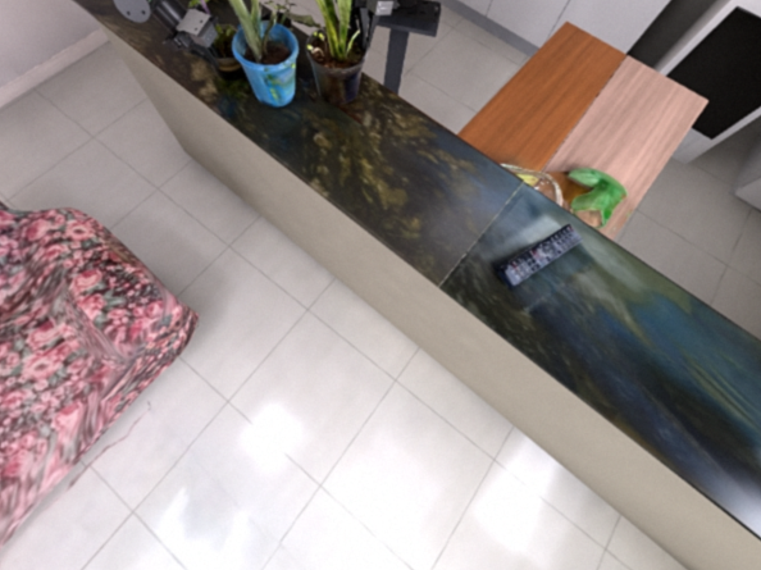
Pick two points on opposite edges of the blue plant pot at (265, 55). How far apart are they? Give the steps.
True size ≈ 12.1 cm
Edge pixels: (231, 47), (278, 23)
Size in the image = √((278 - 231)² + (47 - 23)²) = 53 px
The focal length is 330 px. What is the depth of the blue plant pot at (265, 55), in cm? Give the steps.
Distance = focal length × true size / size in the image = 330 × 12.1 / 53 = 75.3 cm
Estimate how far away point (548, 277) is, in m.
0.70
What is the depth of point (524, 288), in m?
0.69
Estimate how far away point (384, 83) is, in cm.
112.7
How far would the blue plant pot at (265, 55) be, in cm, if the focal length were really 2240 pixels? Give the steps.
Distance = focal length × true size / size in the image = 2240 × 12.1 / 53 = 511.4 cm
